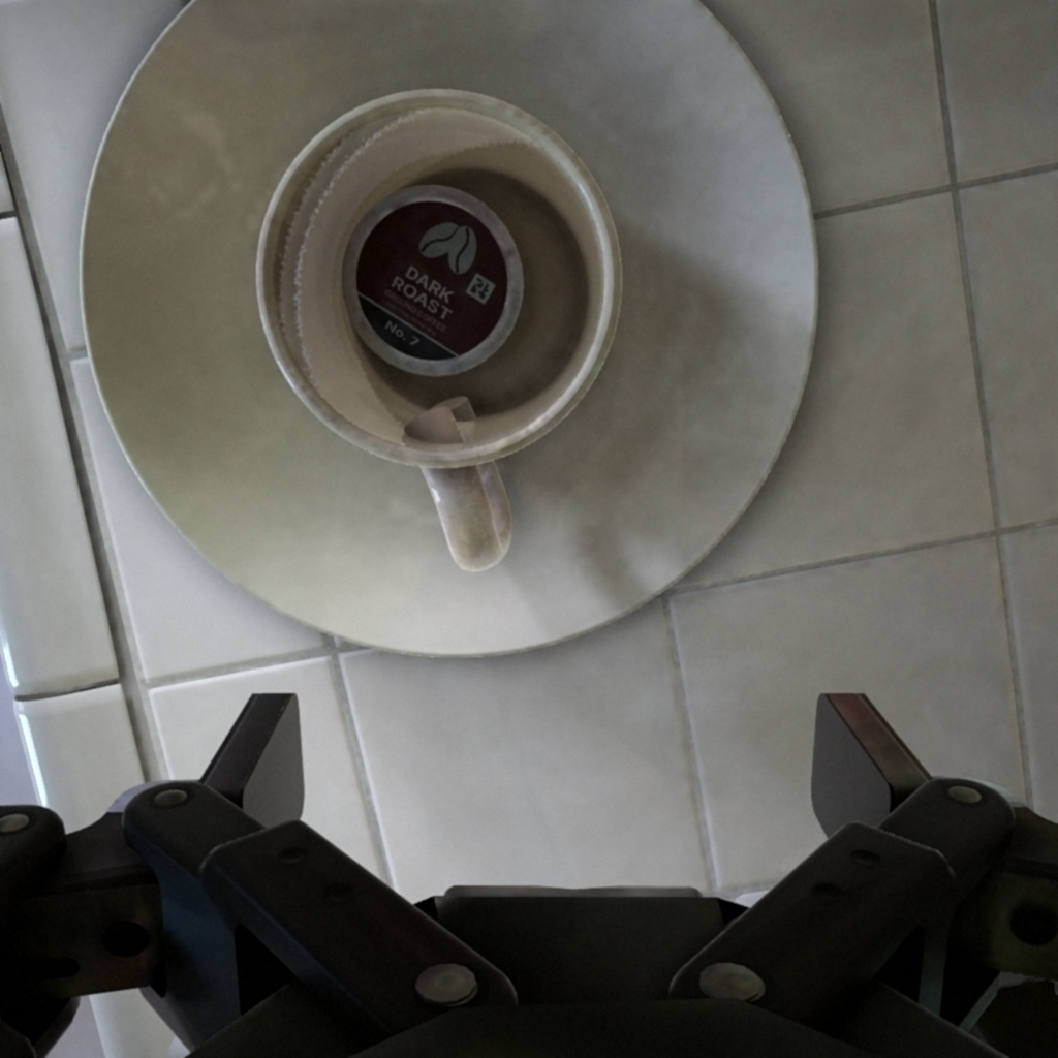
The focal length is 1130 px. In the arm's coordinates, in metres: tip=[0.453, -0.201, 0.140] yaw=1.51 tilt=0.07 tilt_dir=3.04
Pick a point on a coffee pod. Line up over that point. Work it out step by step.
Coffee pod: at (419, 269)
Spot straight below the gripper: (544, 543)
Offset right in the picture ≈ -0.033 m
Offset up in the picture ≈ 0.083 m
Picture right, in the arm's axes = (cos(yaw), sin(yaw)) = (cos(1.51), sin(1.51)) = (0.061, 0.998)
Picture up, in the arm's axes = (-sin(yaw), cos(yaw)) = (-0.998, 0.061)
Move = offset right * picture right + offset up * picture up = -0.033 * (0.061, 0.998) + 0.083 * (-0.998, 0.061) = (-0.085, -0.028) m
Target = tip + move = (0.453, -0.201) + (-0.085, -0.028) = (0.368, -0.229) m
Distance to move = sqrt((-0.085)^2 + (-0.028)^2) = 0.089 m
Lined up before the move (within 0.02 m)? 0.089 >= 0.02, so no
